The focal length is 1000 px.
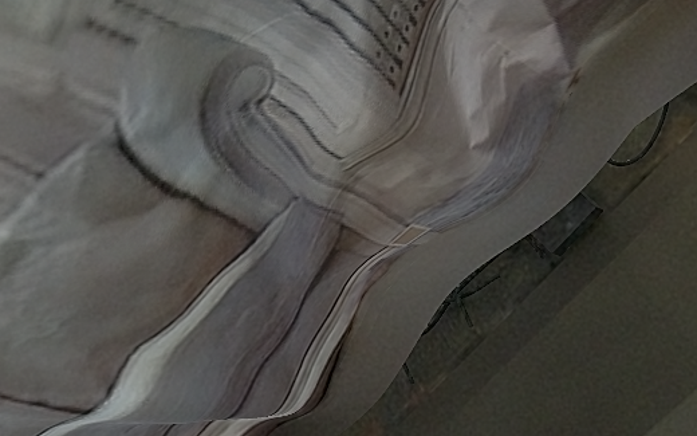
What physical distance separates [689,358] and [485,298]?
397 millimetres

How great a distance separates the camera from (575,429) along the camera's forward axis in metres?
1.60

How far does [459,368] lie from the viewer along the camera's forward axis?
1778 mm

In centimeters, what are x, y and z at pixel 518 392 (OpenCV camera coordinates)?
(29.1, 29.9, 168.7)

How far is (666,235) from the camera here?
5.114 feet

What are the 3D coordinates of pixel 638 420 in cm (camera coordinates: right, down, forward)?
(45.7, 31.9, 153.1)

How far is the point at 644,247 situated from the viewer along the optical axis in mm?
1581

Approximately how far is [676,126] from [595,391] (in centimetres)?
44.7

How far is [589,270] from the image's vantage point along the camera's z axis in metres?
1.64

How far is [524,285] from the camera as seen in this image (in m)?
1.72

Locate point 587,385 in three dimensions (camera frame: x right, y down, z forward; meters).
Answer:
(0.392, 0.274, 1.601)

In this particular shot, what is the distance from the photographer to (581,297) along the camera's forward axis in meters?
1.64

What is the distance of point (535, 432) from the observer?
1650 mm

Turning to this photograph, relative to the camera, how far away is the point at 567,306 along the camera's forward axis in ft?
5.43
